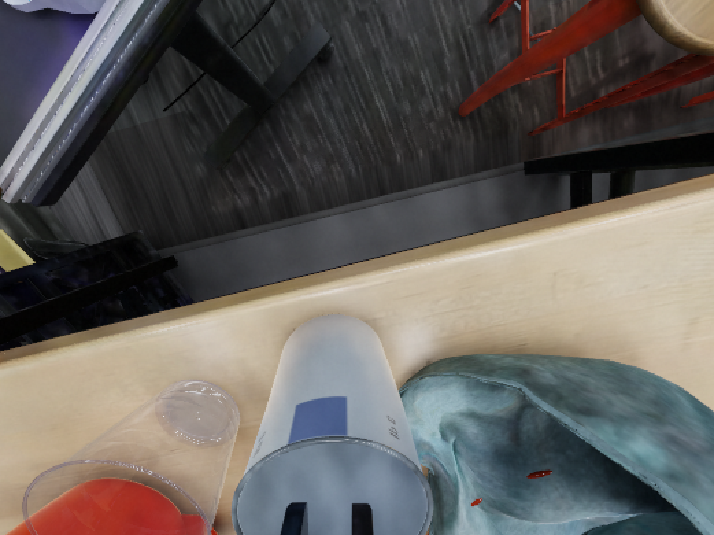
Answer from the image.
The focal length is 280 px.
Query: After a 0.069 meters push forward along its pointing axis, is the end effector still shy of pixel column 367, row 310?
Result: Yes.
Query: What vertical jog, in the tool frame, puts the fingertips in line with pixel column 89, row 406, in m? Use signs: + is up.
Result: -0.040
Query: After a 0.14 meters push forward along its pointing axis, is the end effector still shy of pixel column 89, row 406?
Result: No.
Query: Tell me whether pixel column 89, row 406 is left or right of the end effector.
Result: left
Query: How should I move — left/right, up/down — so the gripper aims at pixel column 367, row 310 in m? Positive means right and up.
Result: (+0.017, +0.035)
